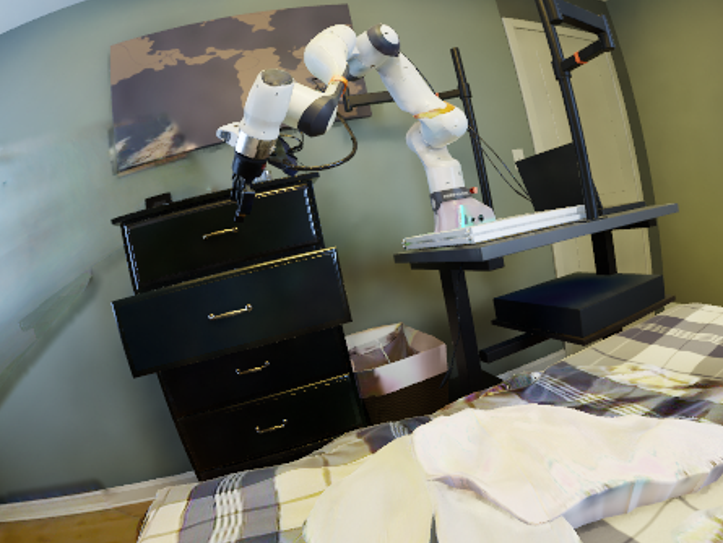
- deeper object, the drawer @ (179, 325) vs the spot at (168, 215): the spot at (168, 215)
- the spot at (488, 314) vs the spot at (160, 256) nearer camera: the spot at (160, 256)
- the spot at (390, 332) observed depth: 1828 millimeters
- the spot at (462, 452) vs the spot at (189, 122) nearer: the spot at (462, 452)
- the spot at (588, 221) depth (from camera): 1011 millimeters
